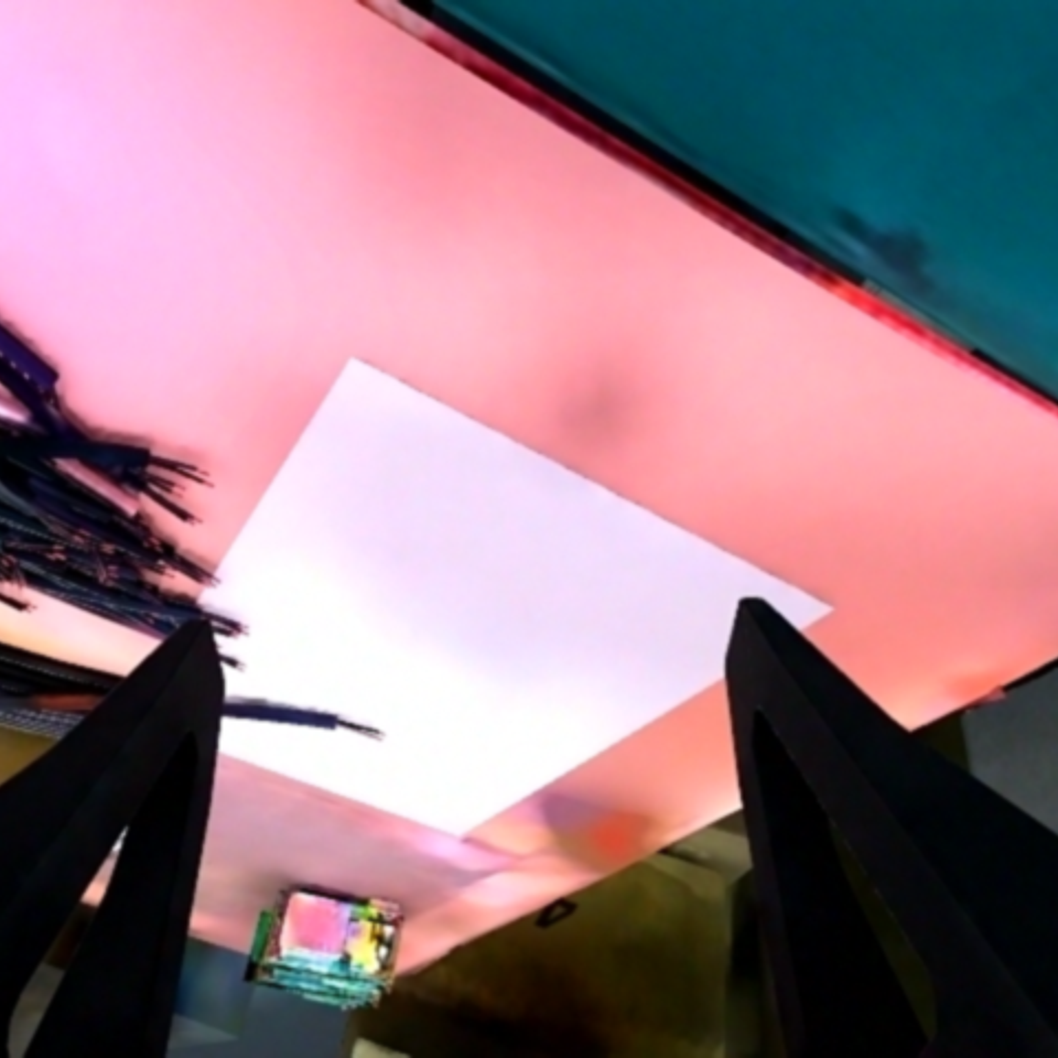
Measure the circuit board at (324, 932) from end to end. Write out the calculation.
Physical span ~ 8.9 cm
Edges: (271, 922), (398, 948)
Apparent span = sqrt((398 - 271)**2 + (948 - 922)**2) = 130 px
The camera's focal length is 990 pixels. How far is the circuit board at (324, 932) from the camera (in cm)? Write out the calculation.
Depth = focal length * physical span / apparent span = 990 * 8.9 / 130 = 67.8 cm
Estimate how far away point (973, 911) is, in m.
0.075
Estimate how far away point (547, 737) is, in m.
0.467
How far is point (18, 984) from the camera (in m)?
0.083
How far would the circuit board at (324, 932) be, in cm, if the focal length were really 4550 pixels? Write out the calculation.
Depth = focal length * physical span / apparent span = 4550 * 8.9 / 130 = 311.5 cm
